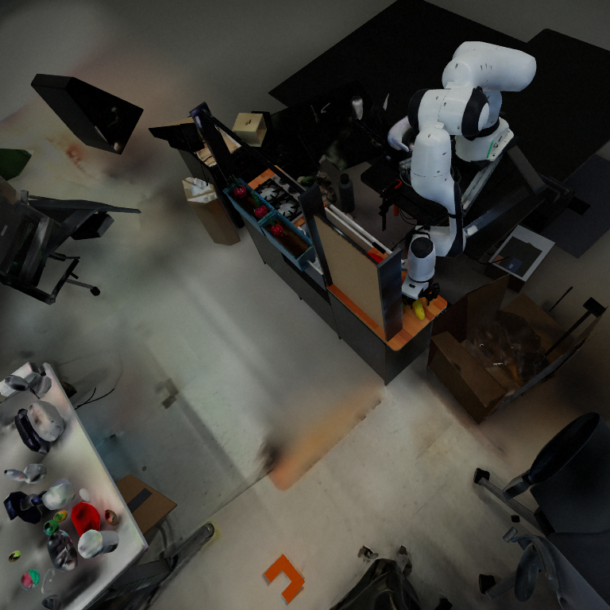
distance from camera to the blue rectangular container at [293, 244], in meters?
About 1.66 m.

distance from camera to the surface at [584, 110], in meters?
About 1.67 m.

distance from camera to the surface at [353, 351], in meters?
About 2.16 m.

